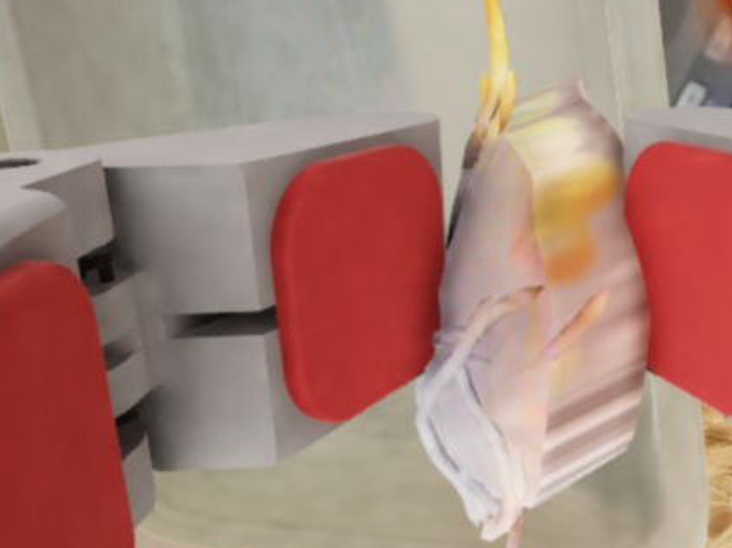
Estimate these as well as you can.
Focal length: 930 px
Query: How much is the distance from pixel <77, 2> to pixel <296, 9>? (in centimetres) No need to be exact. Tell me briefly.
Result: I get 7 cm.
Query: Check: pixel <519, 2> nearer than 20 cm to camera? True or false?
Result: false
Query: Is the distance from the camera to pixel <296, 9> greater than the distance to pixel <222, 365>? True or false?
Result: true
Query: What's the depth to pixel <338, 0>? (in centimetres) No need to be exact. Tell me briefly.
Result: Pixel <338, 0> sits about 32 cm away.
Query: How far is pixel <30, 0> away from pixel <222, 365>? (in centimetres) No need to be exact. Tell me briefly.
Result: 22 cm or so.
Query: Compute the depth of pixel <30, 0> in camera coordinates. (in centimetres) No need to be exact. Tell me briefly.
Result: Maybe 29 cm.
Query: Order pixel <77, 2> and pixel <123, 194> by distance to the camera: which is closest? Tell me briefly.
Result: Pixel <123, 194>, by the look of it.
